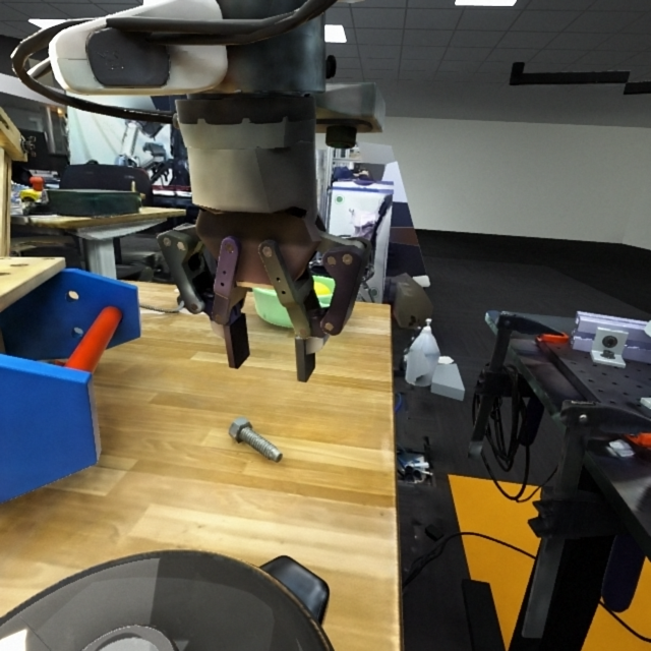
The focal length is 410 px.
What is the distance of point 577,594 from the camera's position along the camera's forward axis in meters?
0.54

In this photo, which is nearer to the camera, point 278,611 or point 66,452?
point 278,611

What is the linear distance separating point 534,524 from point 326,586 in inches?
12.20

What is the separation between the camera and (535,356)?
570 millimetres

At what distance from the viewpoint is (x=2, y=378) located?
230mm

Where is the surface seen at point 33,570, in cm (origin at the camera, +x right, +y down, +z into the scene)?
(-15.9, 13.3, 22.5)

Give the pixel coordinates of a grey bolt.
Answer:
(239, 428)

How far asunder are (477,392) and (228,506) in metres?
0.47

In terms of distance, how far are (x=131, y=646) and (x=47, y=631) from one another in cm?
3.7

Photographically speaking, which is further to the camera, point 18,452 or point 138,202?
point 138,202

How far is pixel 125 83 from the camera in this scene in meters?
0.17

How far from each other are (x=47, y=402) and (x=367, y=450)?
0.23m

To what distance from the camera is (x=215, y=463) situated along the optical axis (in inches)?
12.55

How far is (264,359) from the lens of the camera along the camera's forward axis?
512mm

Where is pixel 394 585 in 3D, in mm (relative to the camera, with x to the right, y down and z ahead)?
(38, 144, 229)

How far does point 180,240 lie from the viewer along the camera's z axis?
266 millimetres

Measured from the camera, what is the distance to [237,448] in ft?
1.11
